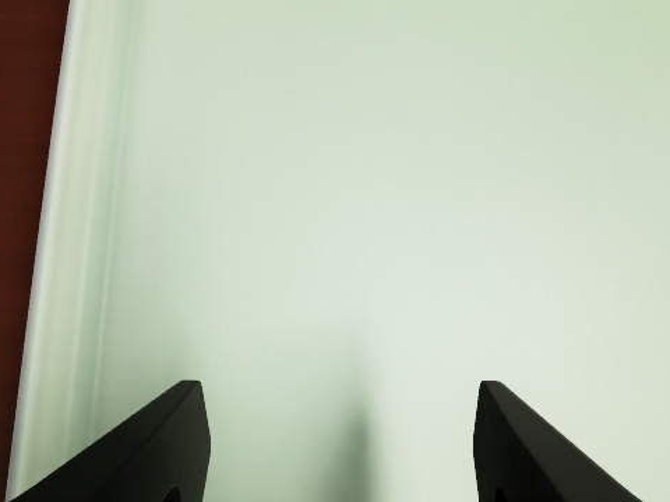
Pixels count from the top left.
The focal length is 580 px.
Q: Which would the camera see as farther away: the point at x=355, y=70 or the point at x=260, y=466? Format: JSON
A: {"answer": "point at x=355, y=70"}
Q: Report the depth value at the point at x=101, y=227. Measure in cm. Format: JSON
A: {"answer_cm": 15.8}
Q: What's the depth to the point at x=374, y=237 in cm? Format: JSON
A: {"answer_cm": 15.9}
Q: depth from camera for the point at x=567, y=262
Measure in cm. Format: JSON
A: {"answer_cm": 15.8}
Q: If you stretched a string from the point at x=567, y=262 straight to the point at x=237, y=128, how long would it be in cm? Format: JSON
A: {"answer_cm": 10.0}
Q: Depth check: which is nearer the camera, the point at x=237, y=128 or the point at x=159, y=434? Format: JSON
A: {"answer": "point at x=159, y=434"}
